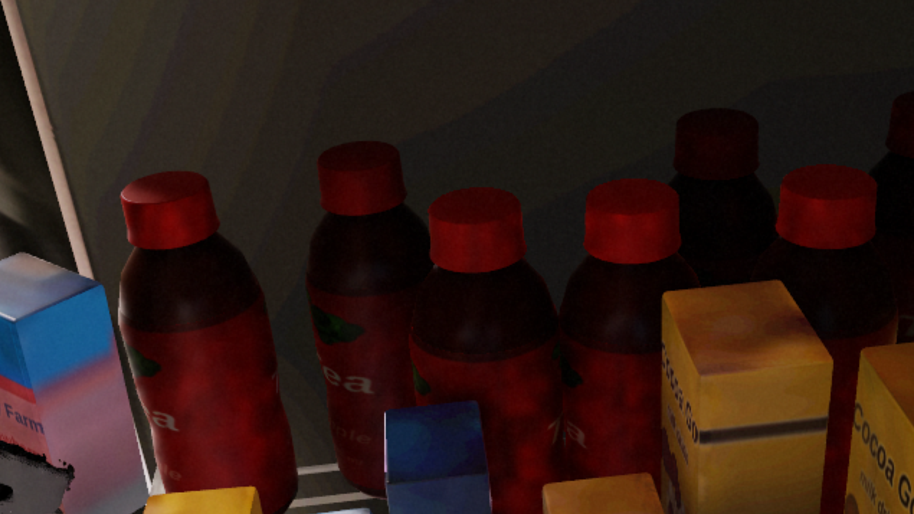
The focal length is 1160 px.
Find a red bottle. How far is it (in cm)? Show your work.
Location: (210, 367)
Opposite edges: (138, 396), (277, 368)
Span in pixels = sqrt((277 - 138)^2 + (396 - 368)^2) = 142 px
Physical span ≈ 4.9 cm
Depth = focal length * physical span / span in pixels = 1160 * 4.9 / 142 = 40.0 cm
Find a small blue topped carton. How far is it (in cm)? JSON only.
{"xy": [423, 438], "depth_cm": 35.0}
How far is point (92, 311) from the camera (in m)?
0.335
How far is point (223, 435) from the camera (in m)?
0.414
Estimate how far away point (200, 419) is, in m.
0.408
